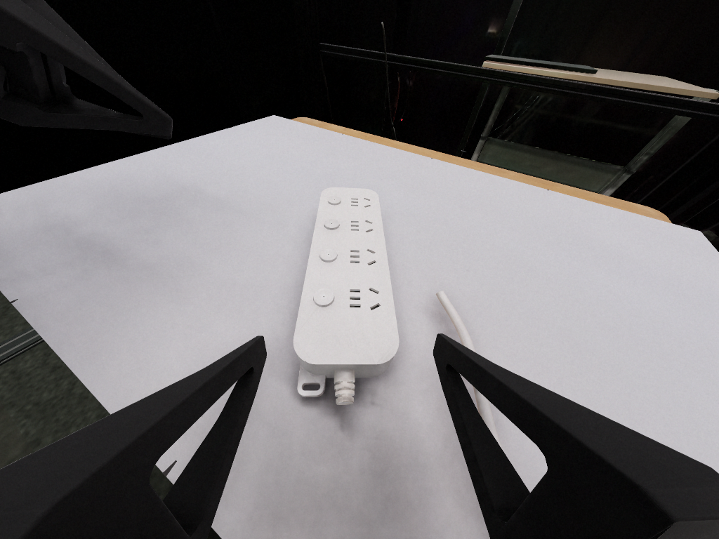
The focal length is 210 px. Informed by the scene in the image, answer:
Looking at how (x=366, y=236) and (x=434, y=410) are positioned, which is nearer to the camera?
(x=434, y=410)

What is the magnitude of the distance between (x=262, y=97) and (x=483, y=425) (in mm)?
1847

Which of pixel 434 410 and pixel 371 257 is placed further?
pixel 371 257

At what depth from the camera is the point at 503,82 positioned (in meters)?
0.842

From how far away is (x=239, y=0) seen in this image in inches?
41.72

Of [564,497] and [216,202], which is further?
[216,202]

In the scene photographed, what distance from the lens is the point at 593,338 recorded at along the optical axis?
0.582 feet

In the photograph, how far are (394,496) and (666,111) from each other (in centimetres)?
134.1

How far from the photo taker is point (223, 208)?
0.264m

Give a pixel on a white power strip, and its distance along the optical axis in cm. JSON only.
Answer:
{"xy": [358, 324], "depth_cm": 13.9}

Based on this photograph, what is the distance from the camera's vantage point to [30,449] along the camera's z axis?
569 millimetres

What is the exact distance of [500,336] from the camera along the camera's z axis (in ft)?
0.569

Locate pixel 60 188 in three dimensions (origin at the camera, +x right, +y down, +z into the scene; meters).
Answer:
(-0.384, -0.104, 0.269)

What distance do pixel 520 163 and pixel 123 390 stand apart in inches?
75.99

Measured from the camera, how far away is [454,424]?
91 mm

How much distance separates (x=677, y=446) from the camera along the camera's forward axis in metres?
0.132

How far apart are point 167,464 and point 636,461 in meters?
0.186

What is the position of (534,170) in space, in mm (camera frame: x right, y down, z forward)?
(1161, -654, 1390)
